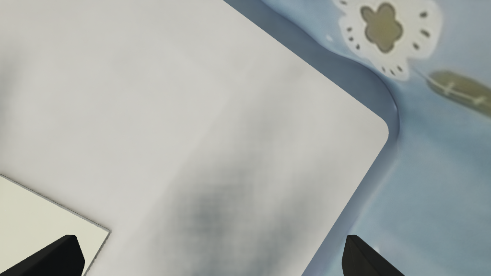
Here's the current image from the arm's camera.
Is the fingertip distance to the spot at column 258, row 168 shorter than 40 cm? Yes or no?
=> Yes
How distant is the spot at column 284, row 206 from the gripper fingertips?
=> 21.9 cm
Tell me whether the jaws would still fall short of the spot at column 26, row 178 once pushed 9.2 cm along their axis. Yes or no?
=> Yes
Is the spot at column 26, row 178 left or right of the gripper, and by how much?
=> Left by 18.9 cm
